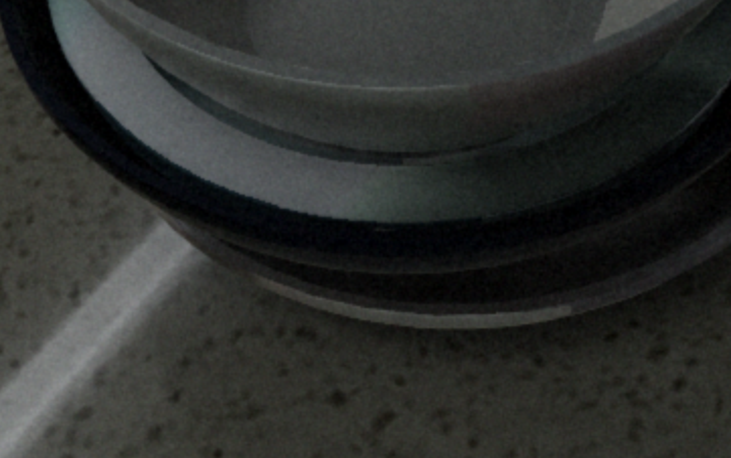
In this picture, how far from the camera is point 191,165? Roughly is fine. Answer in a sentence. The range from the camera to point 191,165 is 25 centimeters.
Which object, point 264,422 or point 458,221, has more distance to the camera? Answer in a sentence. Of point 264,422 and point 458,221, the more distant from the viewpoint is point 264,422.
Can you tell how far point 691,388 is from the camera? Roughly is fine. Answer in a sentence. The depth of point 691,388 is 28 centimeters.
